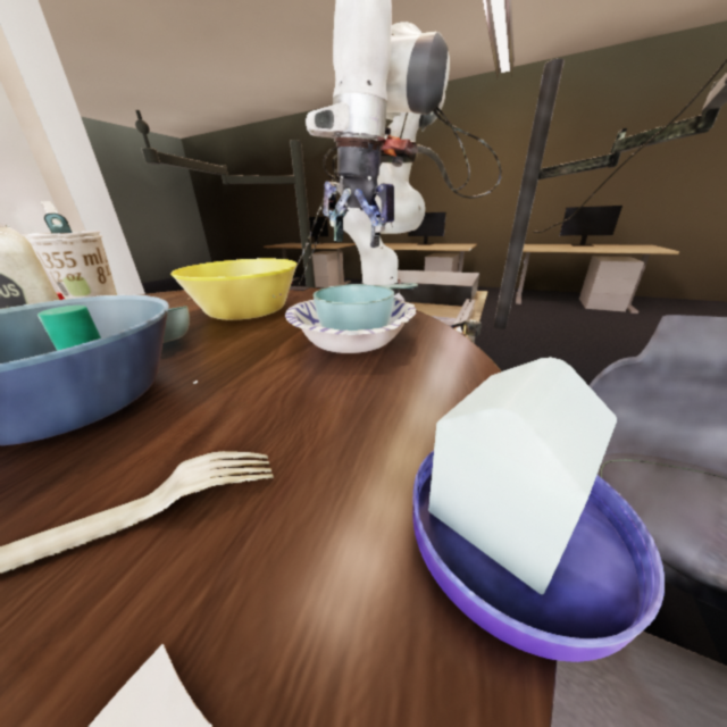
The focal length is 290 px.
A string stretched from point (613, 367) to the yellow bowl near (258, 277) would measure 114.6 centimetres.
The z-distance from the camera to the cream fork near (10, 558) is 12.6 centimetres.
The white patterned dish near (353, 342) lies at a distance from point (119, 645) of about 23.4 centimetres.
From where the picture was taken, the white patterned dish near (353, 342) is about 28.8 centimetres away.
Straight-line distance, point (390, 201) to the cream fork near (10, 558): 55.8 centimetres.
